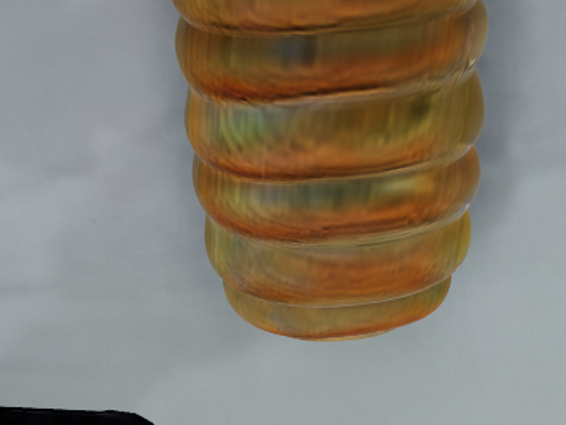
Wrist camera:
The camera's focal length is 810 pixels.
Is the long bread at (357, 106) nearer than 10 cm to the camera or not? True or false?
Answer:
False.
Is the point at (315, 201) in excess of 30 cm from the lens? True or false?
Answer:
False.
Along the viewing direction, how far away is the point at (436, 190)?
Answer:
Close to 17.8 cm.
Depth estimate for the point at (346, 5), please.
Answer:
Roughly 14.8 cm.
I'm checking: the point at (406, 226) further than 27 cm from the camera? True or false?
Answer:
False.
